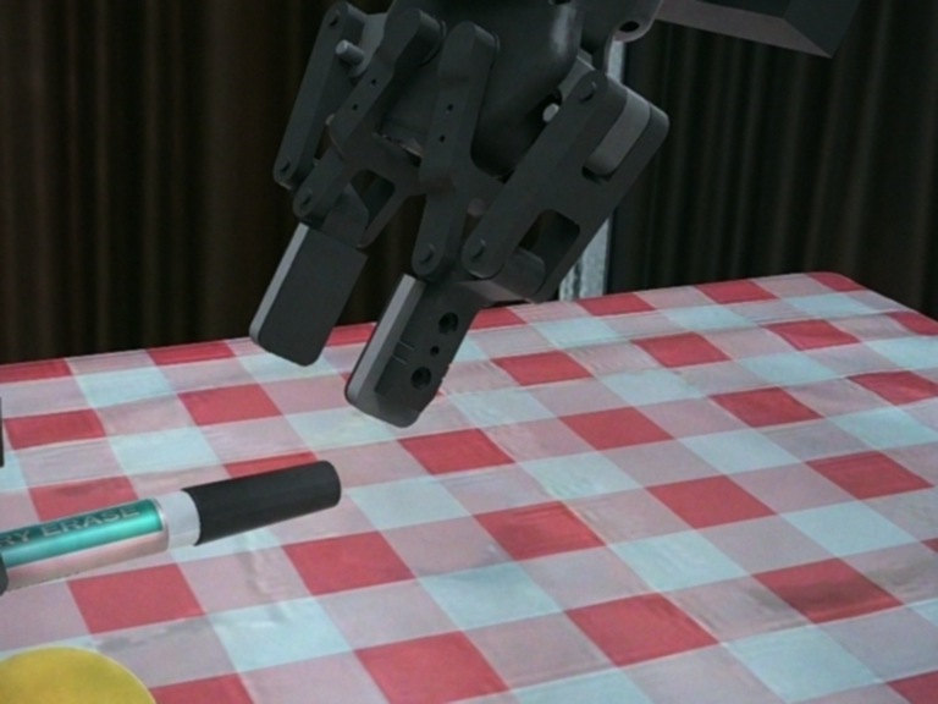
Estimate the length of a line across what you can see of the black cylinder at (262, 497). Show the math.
Physical span ≈ 1.5 cm
Endpoints: (257, 473), (269, 525)
Apparent span = √((269 - 257)² + (525 - 473)²) = 53 px
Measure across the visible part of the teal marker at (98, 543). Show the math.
Physical span ≈ 1.5 cm
Endpoints: (90, 510), (104, 566)
Apparent span = √((104 - 90)² + (566 - 510)²) = 58 px
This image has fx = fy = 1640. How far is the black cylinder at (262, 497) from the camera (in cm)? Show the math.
Depth = focal length · physical span / apparent span = 1640 · 1.5 / 53 = 46.4 cm
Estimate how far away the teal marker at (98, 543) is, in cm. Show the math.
Depth = focal length · physical span / apparent span = 1640 · 1.5 / 58 = 42.4 cm
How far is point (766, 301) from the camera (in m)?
0.937
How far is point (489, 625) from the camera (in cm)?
58.1
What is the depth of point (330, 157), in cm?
47.4
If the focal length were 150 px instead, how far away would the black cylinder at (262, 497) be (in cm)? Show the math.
Depth = focal length · physical span / apparent span = 150 · 1.5 / 53 = 4.2 cm
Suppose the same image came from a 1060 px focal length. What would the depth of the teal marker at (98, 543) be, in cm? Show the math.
Depth = focal length · physical span / apparent span = 1060 · 1.5 / 58 = 27.4 cm
